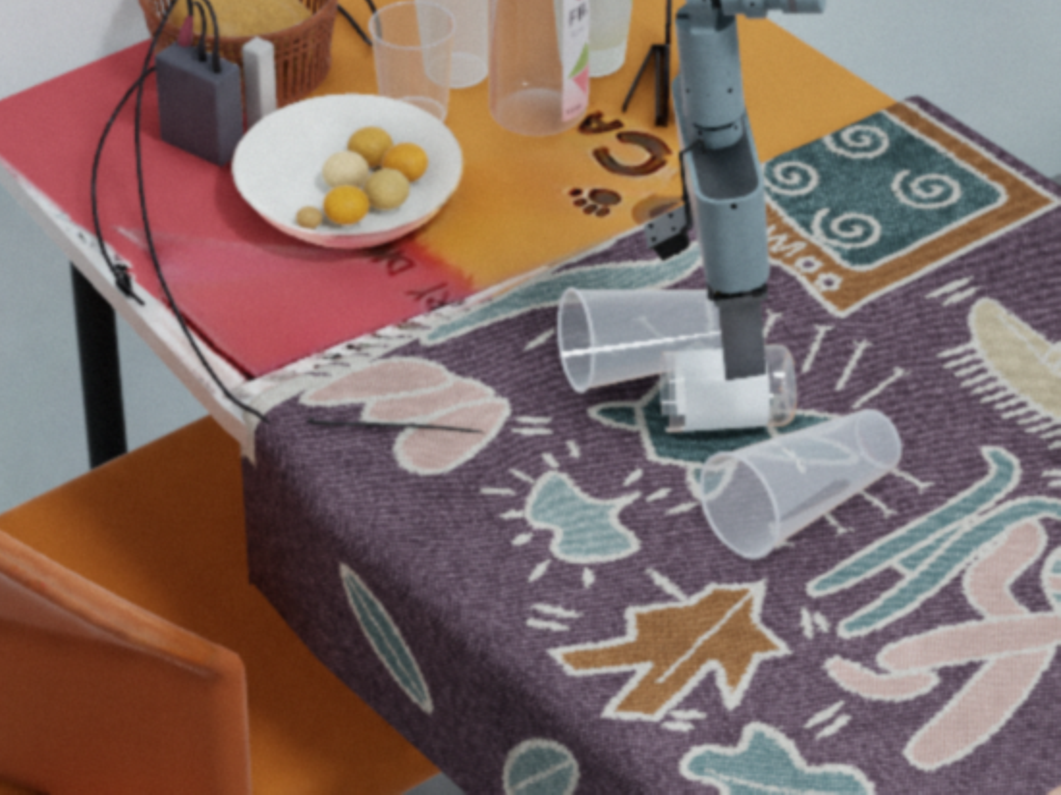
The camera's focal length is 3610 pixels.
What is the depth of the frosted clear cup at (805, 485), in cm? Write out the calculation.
Physical size ~ 15.0 cm
Edge pixels: (706, 515), (900, 457)
Size in pixels = sqrt((900 - 706)**2 + (515 - 457)**2) = 202 px
Depth = focal length * physical size / size in pixels = 3610 * 15.0 / 202 = 268.1 cm
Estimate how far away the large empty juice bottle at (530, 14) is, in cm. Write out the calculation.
Physical size ~ 8.3 cm
Edge pixels: (488, 14), (589, 14)
Size in pixels = 589 - 488 = 101 px
Depth = focal length * physical size / size in pixels = 3610 * 8.3 / 101 = 296.7 cm
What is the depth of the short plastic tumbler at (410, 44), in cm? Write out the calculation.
Physical size ~ 8.9 cm
Edge pixels: (405, 102), (414, 0)
Size in pixels = sqrt((414 - 405)**2 + (102 - 0)**2) = 102 px
Depth = focal length * physical size / size in pixels = 3610 * 8.9 / 102 = 315.0 cm
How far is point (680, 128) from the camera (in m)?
2.54
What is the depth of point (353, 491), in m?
2.63
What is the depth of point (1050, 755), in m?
2.41
